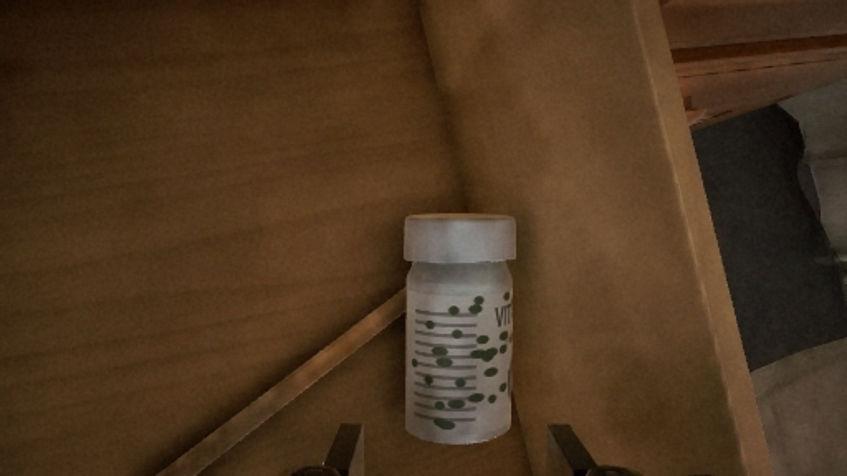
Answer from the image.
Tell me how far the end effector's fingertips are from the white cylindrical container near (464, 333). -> 3.8 cm
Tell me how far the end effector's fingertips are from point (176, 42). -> 17.0 cm
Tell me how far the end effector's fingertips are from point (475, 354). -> 3.3 cm
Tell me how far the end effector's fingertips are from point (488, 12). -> 15.3 cm
